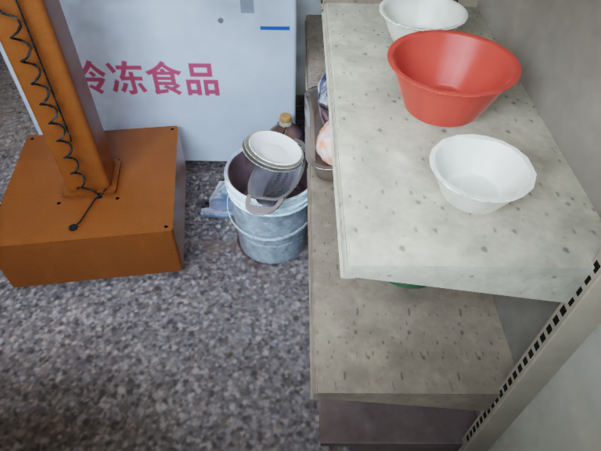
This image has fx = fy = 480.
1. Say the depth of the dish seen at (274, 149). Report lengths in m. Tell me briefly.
Around 1.57 meters.
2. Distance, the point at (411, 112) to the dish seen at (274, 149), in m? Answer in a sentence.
I'd say 0.71 meters.
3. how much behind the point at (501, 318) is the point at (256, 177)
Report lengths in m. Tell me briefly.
About 0.40 meters.
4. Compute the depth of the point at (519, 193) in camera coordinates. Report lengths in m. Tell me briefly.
Maybe 0.70 meters.
